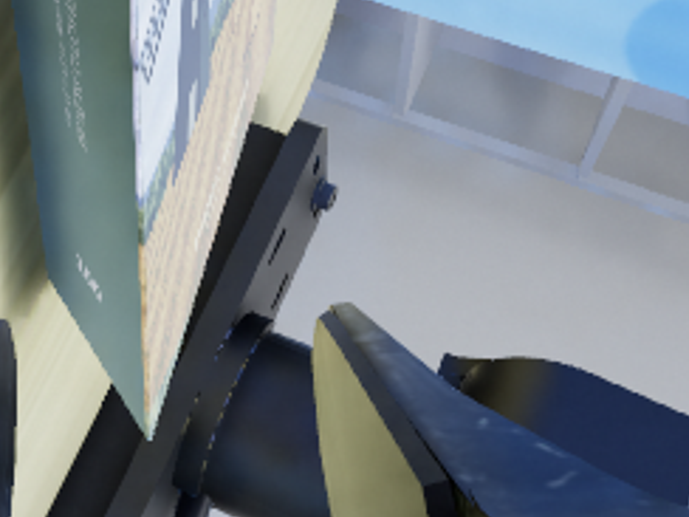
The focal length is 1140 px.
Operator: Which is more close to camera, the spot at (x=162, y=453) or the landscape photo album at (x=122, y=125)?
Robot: the landscape photo album at (x=122, y=125)
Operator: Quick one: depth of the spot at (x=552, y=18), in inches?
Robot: 19.3 inches
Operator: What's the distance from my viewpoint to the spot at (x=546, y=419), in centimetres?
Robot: 33.7 centimetres
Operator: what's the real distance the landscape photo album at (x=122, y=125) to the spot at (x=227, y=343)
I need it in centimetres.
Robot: 19.0 centimetres
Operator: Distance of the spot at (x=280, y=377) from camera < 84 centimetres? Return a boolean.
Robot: true
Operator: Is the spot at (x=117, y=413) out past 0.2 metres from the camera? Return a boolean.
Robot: true
